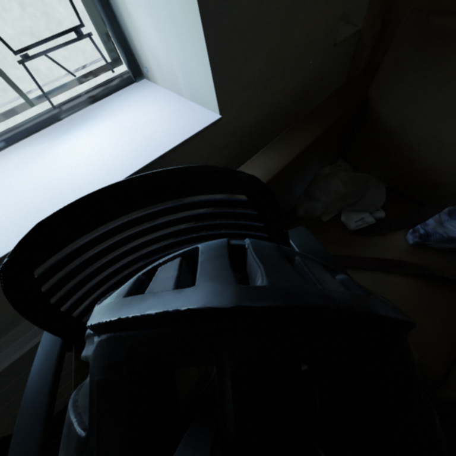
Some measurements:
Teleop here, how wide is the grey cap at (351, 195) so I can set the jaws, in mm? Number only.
140
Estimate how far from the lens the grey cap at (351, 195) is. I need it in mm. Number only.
623
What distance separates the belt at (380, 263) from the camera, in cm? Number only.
56.6
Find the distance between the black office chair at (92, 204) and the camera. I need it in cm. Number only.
30.5
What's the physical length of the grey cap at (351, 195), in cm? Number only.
28.3
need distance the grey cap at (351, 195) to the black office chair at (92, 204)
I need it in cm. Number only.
67.7
